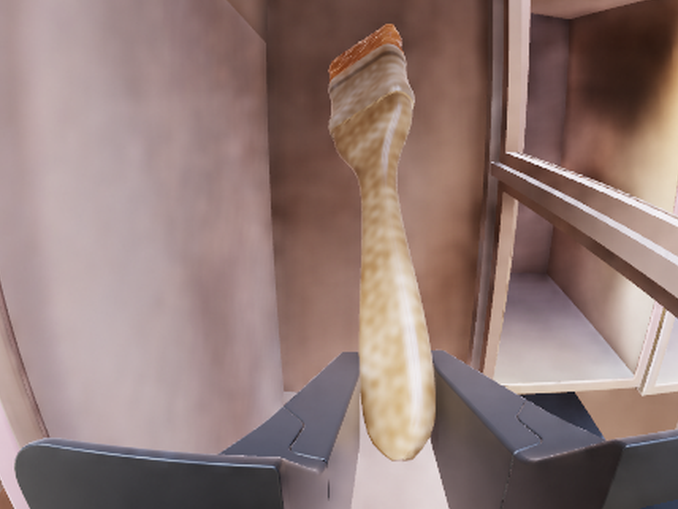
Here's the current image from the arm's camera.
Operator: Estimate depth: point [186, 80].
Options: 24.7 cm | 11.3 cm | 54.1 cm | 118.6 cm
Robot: 11.3 cm
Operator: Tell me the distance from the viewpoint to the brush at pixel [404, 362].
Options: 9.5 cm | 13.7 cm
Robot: 9.5 cm
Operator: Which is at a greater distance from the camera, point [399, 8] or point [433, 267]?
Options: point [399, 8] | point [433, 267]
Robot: point [433, 267]
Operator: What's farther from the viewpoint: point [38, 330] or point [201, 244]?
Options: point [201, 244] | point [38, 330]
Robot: point [201, 244]
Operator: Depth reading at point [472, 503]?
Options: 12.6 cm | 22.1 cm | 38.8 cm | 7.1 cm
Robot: 7.1 cm
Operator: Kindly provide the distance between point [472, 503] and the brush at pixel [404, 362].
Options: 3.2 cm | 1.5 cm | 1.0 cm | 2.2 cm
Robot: 3.2 cm
